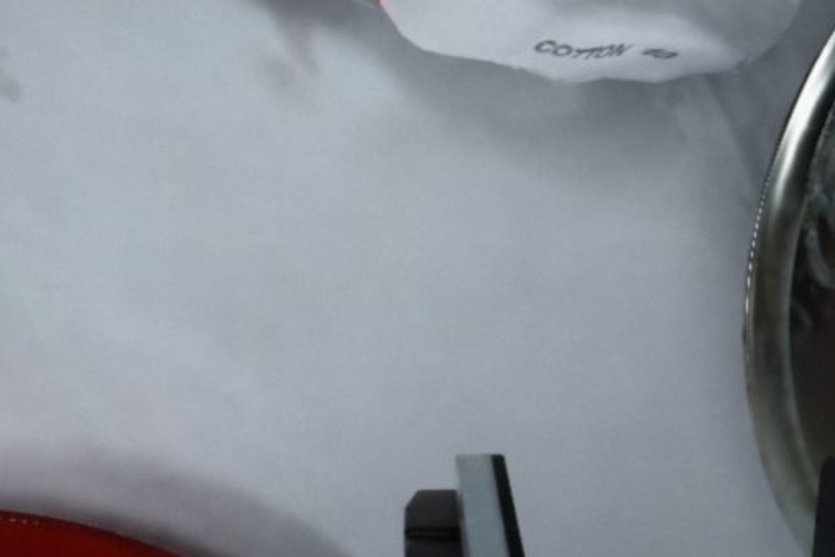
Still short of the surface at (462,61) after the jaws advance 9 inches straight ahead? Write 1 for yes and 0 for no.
0
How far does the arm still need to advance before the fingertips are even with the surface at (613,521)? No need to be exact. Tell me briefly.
6 inches along the approach axis.
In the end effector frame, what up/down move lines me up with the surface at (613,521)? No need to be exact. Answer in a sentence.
The surface at (613,521) is 3 inches down.
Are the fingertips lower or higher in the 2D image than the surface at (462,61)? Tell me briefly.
In the 2D image, the fingertips appear lower than the surface at (462,61).
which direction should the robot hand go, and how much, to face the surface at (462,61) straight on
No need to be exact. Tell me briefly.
Roughly 1 inch left and 2 inches up.
